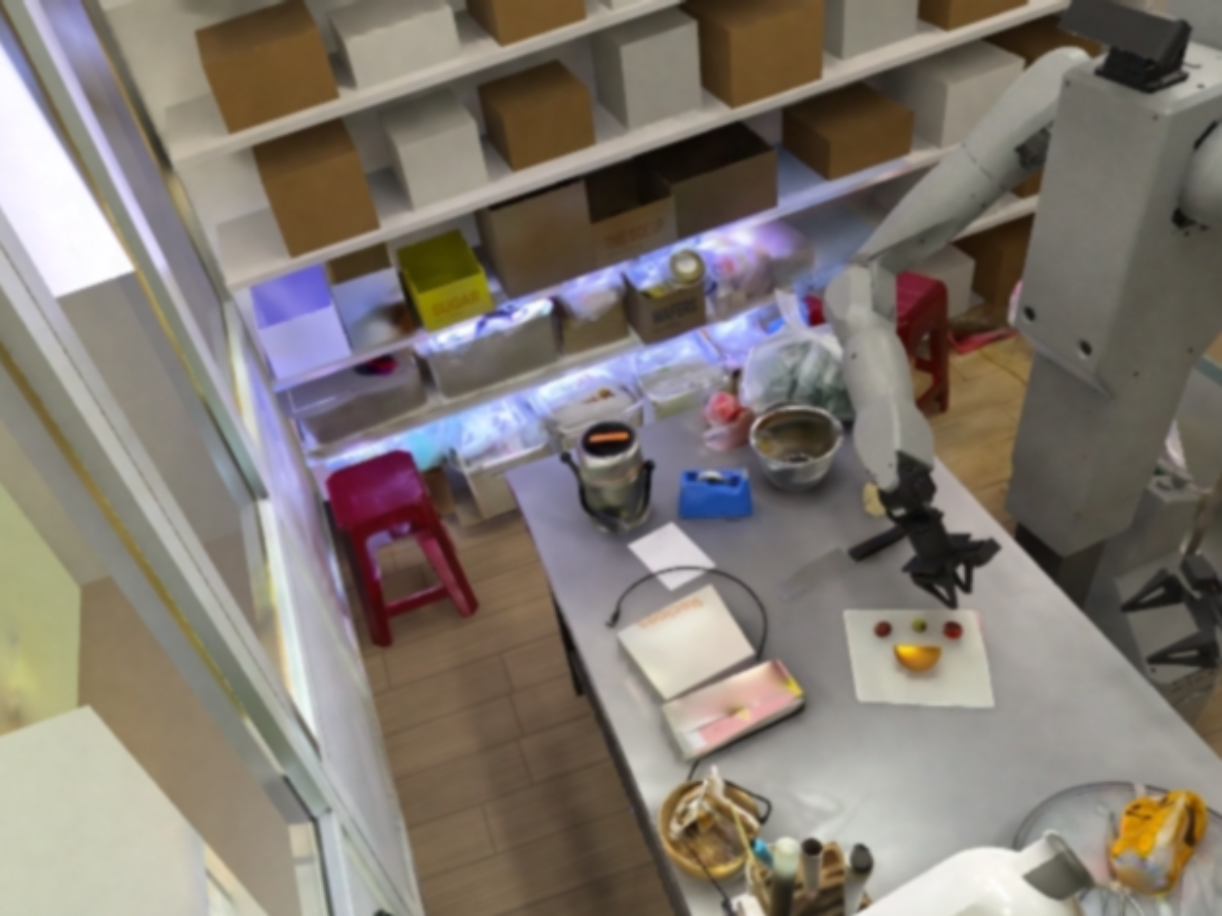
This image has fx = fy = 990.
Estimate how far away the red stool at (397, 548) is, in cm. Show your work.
True size ≈ 46.3 cm
Edges: (365, 460), (419, 608)
Size in the image = √((419 - 365)² + (608 - 460)²) = 158 px
Depth = focal length · true size / size in the image = 990 · 46.3 / 158 = 290.1 cm
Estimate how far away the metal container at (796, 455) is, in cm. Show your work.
True size ≈ 17.3 cm
Edges: (761, 463), (841, 423)
Size in the image = √((841 - 761)² + (463 - 423)²) = 89 px
Depth = focal length · true size / size in the image = 990 · 17.3 / 89 = 192.4 cm
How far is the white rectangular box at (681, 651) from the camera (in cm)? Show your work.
True size ≈ 19.8 cm
Edges: (638, 674), (736, 622)
Size in the image = √((736 - 638)² + (674 - 622)²) = 111 px
Depth = focal length · true size / size in the image = 990 · 19.8 / 111 = 176.6 cm
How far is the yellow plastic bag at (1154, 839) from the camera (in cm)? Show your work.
True size ≈ 13.7 cm
Edges: (1128, 888), (1182, 791)
Size in the image = √((1182 - 1128)² + (888 - 791)²) = 111 px
Depth = focal length · true size / size in the image = 990 · 13.7 / 111 = 122.2 cm
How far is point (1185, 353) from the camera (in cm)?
160.0
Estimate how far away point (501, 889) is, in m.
2.406
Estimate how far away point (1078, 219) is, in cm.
146.1
